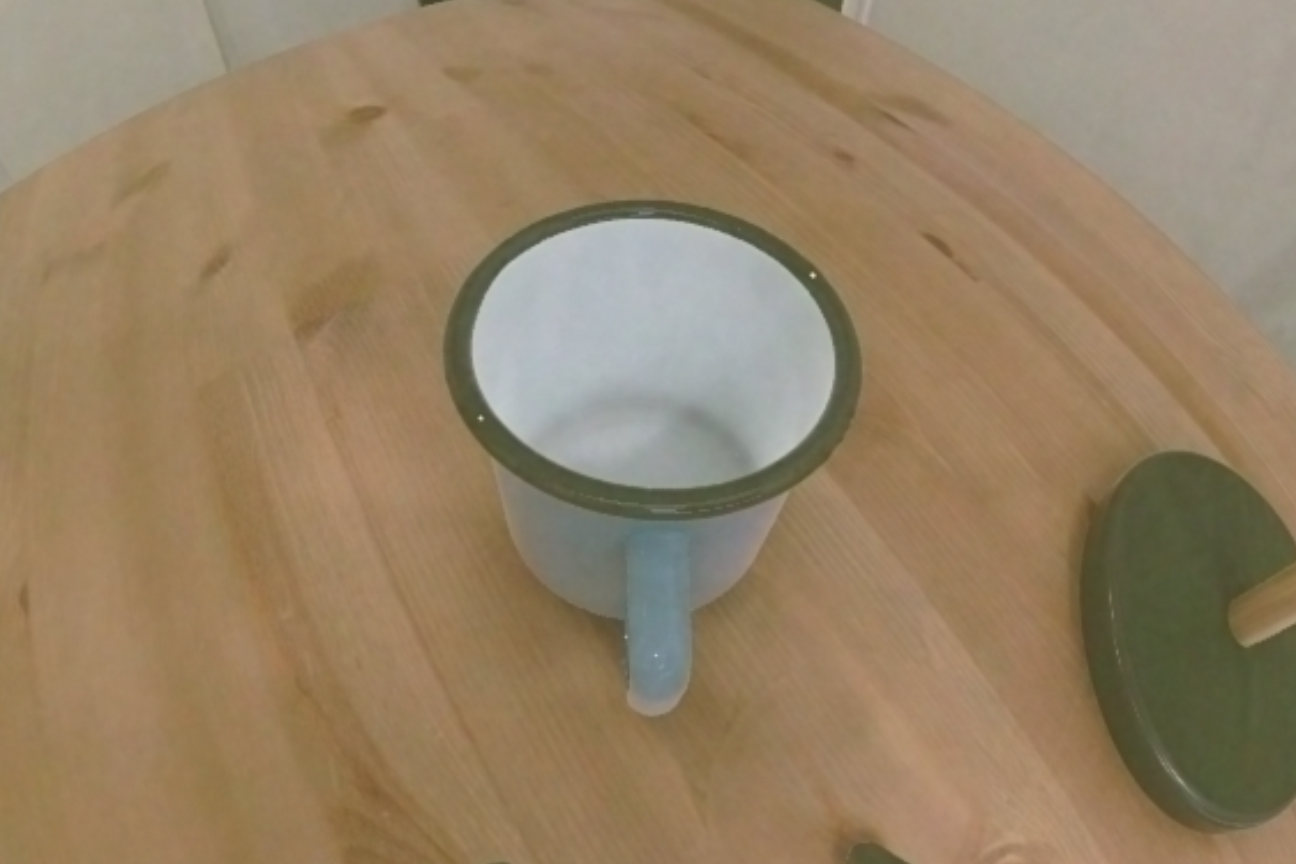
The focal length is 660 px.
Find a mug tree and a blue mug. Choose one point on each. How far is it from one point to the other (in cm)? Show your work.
Mug tree: at (1253, 692), depth ≈ 13.9 cm
Blue mug: at (713, 402), depth ≈ 21.0 cm
Offset across the image ≈ 22.3 cm
Depth offset = 21.0 - 13.9 = 7.1 cm
Distance = √(offset across the image² + depth offset²) = √(22.3² + 7.1²) = 23.4 cm
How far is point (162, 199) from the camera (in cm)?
31.0
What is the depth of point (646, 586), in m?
0.125
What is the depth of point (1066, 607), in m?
0.180
